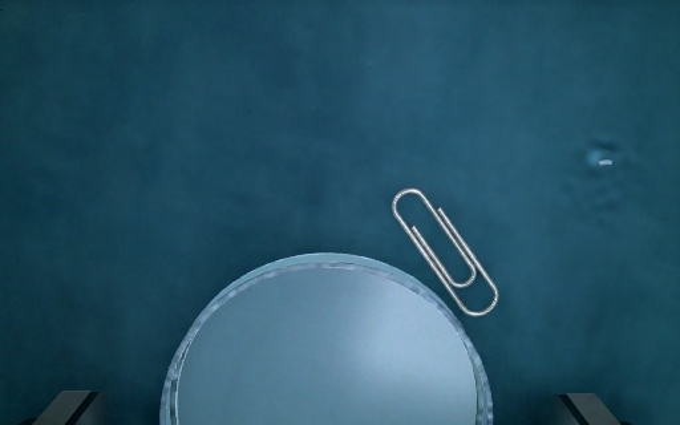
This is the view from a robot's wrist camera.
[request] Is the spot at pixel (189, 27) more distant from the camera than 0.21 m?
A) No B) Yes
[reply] A)
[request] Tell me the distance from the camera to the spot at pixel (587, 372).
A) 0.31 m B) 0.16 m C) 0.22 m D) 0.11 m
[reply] B)
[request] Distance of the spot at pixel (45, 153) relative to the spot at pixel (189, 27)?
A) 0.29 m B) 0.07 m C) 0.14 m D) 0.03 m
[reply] D)
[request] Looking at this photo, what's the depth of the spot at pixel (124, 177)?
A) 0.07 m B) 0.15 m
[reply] B)
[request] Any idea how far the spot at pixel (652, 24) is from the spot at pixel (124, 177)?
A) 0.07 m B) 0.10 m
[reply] B)
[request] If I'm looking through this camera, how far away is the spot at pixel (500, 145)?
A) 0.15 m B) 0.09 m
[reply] A)
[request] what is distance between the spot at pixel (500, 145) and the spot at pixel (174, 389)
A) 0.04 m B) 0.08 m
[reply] B)
